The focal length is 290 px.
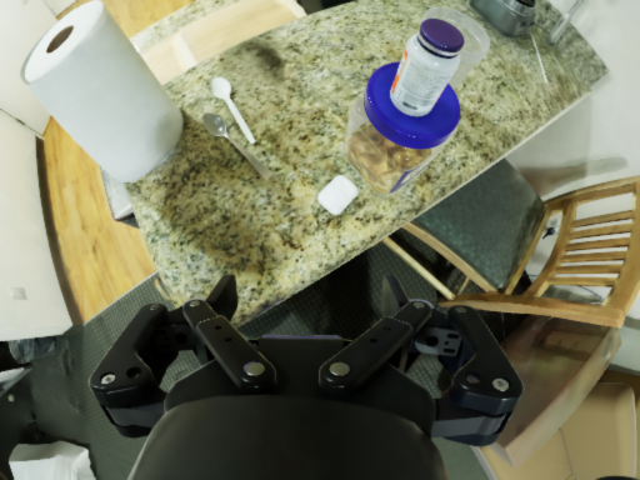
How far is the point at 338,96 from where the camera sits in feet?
1.57

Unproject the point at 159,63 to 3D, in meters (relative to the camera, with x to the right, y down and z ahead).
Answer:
(-0.436, -0.480, 0.602)

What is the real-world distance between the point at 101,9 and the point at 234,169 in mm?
324

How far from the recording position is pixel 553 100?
1.633 ft

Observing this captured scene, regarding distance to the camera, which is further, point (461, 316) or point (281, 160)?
point (281, 160)

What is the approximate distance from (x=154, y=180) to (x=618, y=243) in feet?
3.56

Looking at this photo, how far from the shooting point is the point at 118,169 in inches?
15.83

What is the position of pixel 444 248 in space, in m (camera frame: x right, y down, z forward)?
(0.381, 0.025, 0.836)

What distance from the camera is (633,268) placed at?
0.39 m

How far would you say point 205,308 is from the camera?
0.385 feet

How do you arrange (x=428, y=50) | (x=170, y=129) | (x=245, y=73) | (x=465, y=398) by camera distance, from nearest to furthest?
(x=465, y=398), (x=428, y=50), (x=170, y=129), (x=245, y=73)

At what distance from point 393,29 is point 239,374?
693 millimetres

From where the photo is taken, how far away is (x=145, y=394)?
0.237 feet

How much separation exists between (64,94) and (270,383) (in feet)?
1.26

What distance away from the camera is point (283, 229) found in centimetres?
43.9

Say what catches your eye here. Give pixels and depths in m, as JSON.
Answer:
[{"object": "white paper towel roll", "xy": [126, 94], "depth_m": 0.295}, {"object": "bottle", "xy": [409, 81], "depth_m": 0.234}, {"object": "wooden chair", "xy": [499, 238], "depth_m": 0.773}, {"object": "white spoon", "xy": [216, 88], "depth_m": 0.474}]

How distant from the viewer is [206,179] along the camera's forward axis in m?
0.45

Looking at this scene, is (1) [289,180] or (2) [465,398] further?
(1) [289,180]
